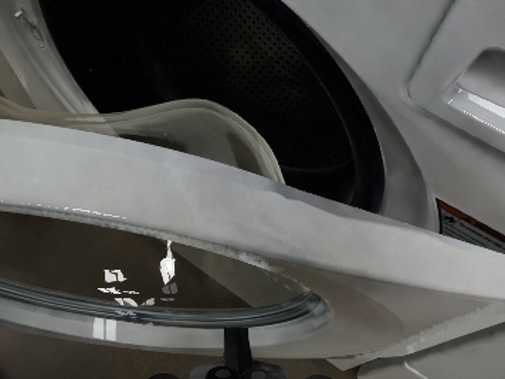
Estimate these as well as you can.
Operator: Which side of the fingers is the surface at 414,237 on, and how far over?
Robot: 10.0 centimeters right.
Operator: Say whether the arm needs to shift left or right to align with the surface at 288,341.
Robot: Right, I think.
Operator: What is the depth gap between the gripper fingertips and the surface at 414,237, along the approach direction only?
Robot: Approximately 5.3 centimeters.
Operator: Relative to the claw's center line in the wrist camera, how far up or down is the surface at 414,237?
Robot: Go 3.7 centimeters up.
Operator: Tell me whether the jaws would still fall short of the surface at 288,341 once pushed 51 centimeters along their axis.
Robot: nope
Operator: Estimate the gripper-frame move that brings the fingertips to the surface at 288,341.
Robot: Shift 6.3 centimeters right, 12.2 centimeters down and 25.7 centimeters forward.
